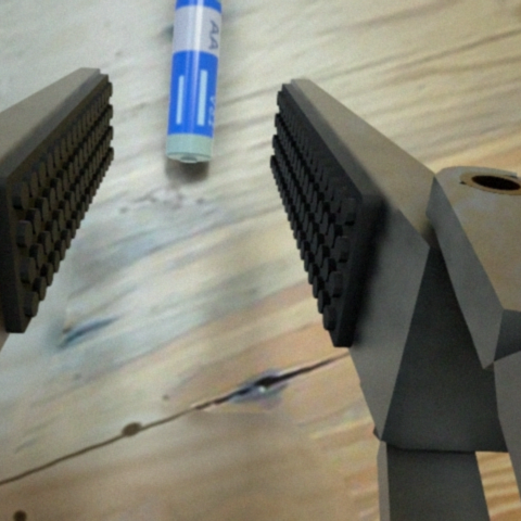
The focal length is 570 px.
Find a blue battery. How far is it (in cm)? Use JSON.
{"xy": [201, 32], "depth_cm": 16.3}
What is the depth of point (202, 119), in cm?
16.5
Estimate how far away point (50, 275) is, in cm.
7.8
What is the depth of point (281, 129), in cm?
11.7
